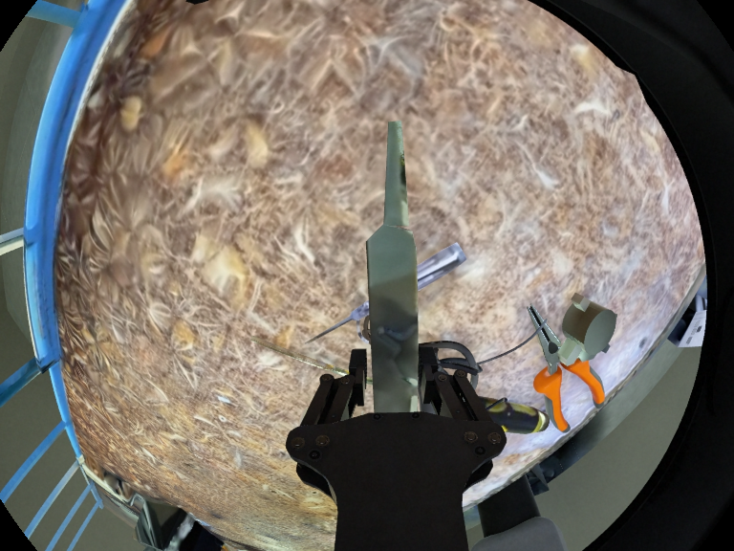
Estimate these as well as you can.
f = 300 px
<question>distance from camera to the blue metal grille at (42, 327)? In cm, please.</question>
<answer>Estimated at 20.5 cm.</answer>
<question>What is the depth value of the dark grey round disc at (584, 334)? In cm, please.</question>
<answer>About 16.8 cm from the camera.</answer>
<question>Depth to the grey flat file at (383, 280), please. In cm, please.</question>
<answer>The depth is 15.0 cm.</answer>
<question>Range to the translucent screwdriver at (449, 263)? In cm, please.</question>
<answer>Close to 17.4 cm.</answer>
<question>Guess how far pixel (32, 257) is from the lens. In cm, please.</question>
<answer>Pixel (32, 257) sits about 16.3 cm away.</answer>
